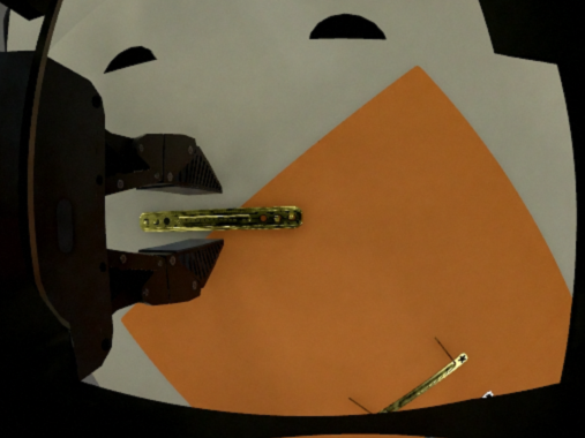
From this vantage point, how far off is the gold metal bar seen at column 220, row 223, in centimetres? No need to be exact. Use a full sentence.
The distance from the camera to the gold metal bar seen at column 220, row 223 is 23 cm.
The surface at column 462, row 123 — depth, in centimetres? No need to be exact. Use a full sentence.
The camera sees the surface at column 462, row 123 at a depth of 21 cm.
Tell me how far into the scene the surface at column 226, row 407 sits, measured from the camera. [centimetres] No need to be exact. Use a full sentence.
The distance from the camera to the surface at column 226, row 407 comes out to 23 cm.
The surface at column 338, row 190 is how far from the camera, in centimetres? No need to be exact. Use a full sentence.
As far as I can tell, the surface at column 338, row 190 is 22 cm from the camera.
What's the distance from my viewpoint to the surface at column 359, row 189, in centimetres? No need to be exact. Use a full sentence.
Relative to the camera, the surface at column 359, row 189 sits at a depth of 22 cm.
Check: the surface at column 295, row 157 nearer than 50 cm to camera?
yes
